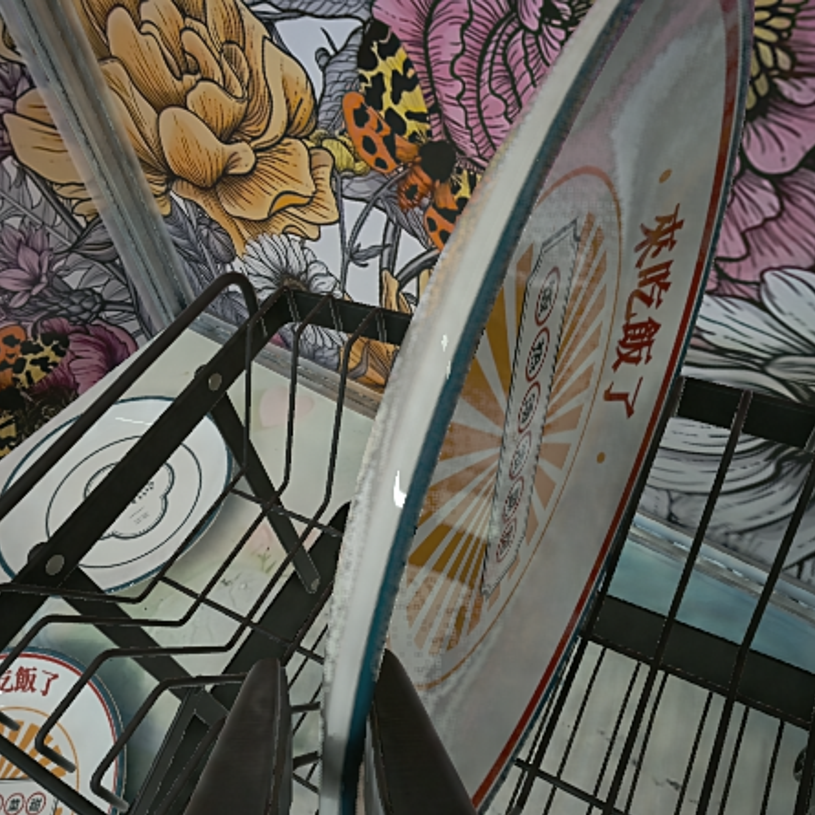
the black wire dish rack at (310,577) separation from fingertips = 13 inches
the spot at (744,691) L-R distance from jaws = right by 9 inches
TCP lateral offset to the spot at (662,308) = right by 4 inches
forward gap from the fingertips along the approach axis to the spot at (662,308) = 5 inches
